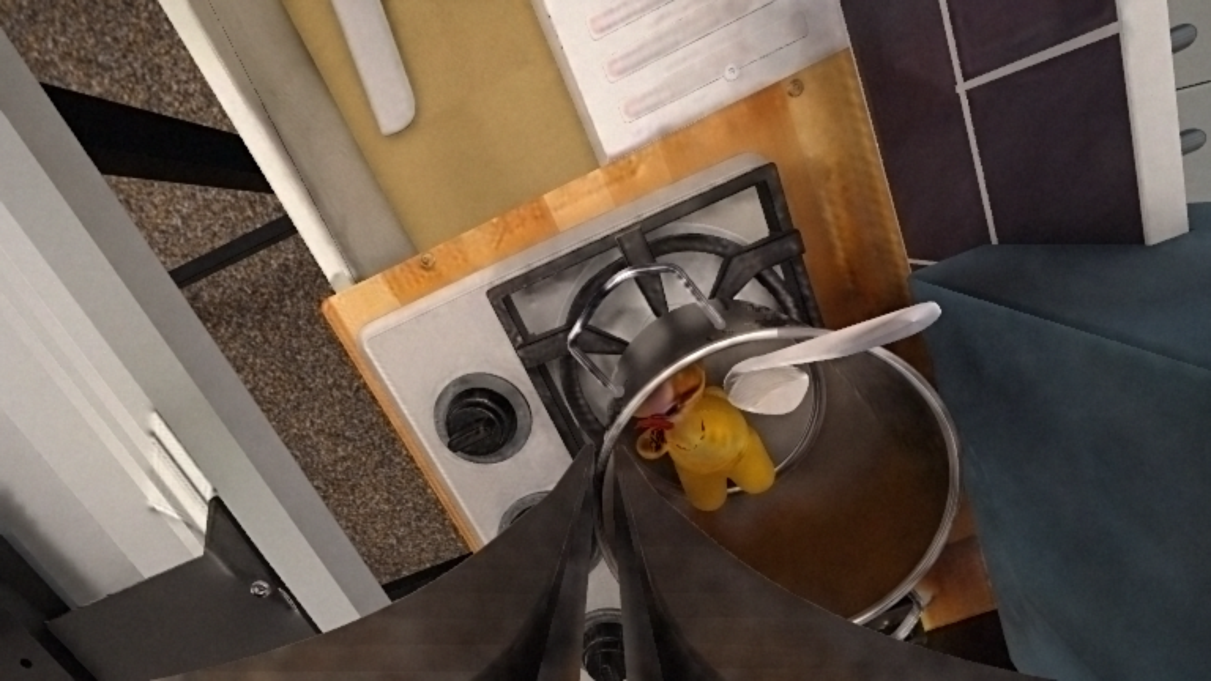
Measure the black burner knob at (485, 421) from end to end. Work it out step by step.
Physical size: about 3.3 cm
Opposite edges: (444, 421), (516, 421)
Size in pixels = 516 - 444 = 72 px
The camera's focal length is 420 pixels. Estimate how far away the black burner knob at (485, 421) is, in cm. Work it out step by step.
Depth = focal length * physical size / size in pixels = 420 * 3.3 / 72 = 19.2 cm
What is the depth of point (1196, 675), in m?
0.10
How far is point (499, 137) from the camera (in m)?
0.28
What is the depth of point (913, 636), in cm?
23.3
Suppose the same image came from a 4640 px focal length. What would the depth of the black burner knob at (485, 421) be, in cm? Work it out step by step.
Depth = focal length * physical size / size in pixels = 4640 * 3.3 / 72 = 212.7 cm
